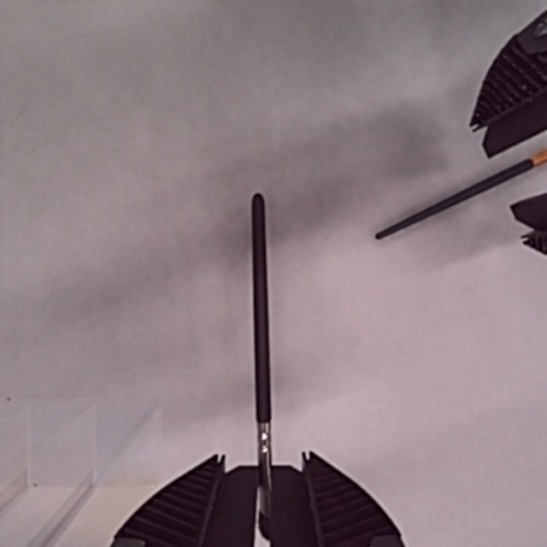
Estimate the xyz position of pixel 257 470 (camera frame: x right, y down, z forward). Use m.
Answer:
(-0.007, 0.085, 0.120)

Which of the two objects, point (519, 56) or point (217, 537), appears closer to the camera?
point (217, 537)

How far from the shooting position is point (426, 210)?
6.94 inches

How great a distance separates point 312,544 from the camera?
0.263 ft

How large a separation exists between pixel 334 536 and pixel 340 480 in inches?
0.86

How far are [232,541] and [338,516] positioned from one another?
1.28 inches

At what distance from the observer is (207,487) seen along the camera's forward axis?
10.1cm

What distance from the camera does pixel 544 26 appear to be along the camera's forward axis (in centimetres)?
9.9

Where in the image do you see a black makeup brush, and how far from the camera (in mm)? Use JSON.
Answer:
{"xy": [263, 466], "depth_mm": 118}

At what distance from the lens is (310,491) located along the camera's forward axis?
0.10 m

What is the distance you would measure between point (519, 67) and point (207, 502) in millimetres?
202

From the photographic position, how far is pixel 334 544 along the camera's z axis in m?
0.08

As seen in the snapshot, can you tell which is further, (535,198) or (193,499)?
(535,198)

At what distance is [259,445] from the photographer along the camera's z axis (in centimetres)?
11.9

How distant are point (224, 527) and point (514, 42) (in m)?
0.21

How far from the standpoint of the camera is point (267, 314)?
12.1 centimetres

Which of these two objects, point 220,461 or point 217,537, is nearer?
point 217,537

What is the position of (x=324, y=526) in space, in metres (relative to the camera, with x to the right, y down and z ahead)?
(0.015, 0.076, 0.083)
